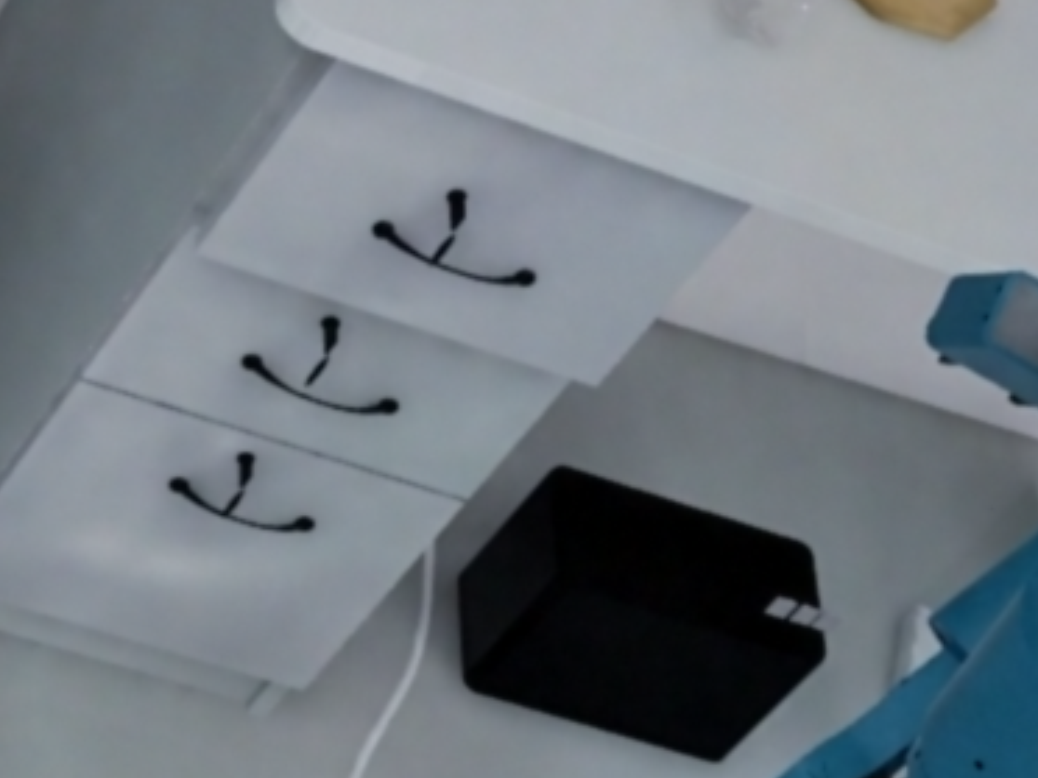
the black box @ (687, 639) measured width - 0.20 metres
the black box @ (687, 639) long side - 0.29 metres
